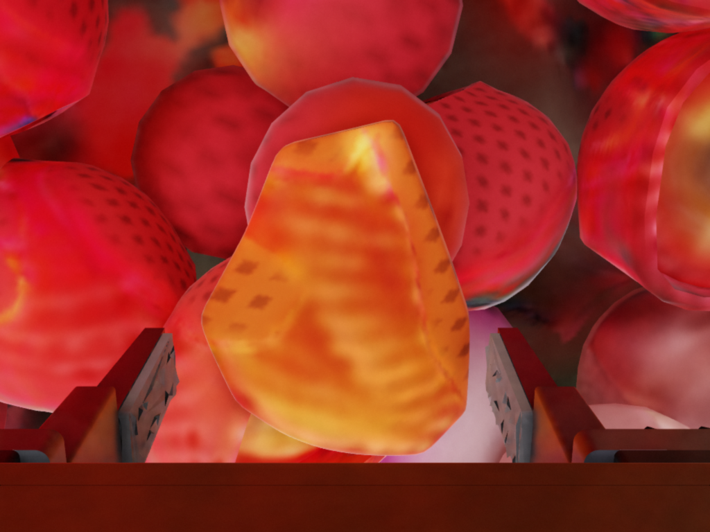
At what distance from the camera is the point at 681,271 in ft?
0.81

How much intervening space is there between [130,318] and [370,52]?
0.10 meters

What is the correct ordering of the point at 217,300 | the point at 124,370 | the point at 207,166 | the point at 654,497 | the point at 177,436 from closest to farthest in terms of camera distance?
the point at 654,497, the point at 124,370, the point at 217,300, the point at 177,436, the point at 207,166

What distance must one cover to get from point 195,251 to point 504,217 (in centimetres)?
9.9

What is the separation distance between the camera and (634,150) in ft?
0.74

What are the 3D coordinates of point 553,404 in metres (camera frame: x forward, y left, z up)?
(0.144, -0.034, -0.023)

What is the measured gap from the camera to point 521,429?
15.4 cm

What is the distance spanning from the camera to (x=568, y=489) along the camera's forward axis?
0.339ft

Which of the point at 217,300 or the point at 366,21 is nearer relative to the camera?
the point at 217,300

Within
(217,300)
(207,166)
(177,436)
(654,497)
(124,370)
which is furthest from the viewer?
(207,166)

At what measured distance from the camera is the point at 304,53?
9.09 inches

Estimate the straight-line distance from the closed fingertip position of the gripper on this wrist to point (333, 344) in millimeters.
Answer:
7

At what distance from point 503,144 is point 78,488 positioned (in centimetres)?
15.7

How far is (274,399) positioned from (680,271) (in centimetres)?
12.7

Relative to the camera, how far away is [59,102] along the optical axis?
21.7 centimetres

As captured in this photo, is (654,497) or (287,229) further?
(287,229)

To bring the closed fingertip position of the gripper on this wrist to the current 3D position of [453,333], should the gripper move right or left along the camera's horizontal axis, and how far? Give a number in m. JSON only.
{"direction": "right", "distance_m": 0.028}

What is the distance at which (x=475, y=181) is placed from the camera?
225 millimetres

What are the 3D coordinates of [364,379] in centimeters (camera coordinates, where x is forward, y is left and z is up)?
(18.7, -0.2, -2.5)

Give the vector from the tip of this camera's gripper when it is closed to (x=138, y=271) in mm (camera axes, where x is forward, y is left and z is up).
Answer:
(38, 53, 20)

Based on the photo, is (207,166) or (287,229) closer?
(287,229)

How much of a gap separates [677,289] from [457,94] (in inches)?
3.19

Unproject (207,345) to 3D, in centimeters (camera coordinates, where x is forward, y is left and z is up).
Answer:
(21.9, 3.8, -2.0)

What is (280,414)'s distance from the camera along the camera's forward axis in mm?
198

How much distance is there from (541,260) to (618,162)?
1.36 inches

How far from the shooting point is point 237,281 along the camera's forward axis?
18.8cm

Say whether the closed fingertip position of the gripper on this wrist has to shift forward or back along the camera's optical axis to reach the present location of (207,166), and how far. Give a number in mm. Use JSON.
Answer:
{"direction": "forward", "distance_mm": 53}
